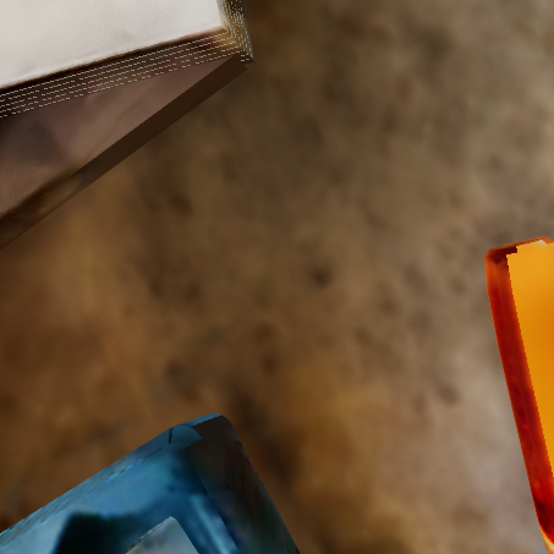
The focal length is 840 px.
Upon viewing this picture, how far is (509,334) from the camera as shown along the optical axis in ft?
0.914

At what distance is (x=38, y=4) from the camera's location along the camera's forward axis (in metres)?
0.318

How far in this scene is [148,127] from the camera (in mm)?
340

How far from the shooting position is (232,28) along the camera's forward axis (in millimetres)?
316

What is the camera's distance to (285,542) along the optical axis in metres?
0.315

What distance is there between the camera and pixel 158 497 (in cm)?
29.4

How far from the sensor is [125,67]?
1.058ft

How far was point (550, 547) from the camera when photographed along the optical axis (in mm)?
286
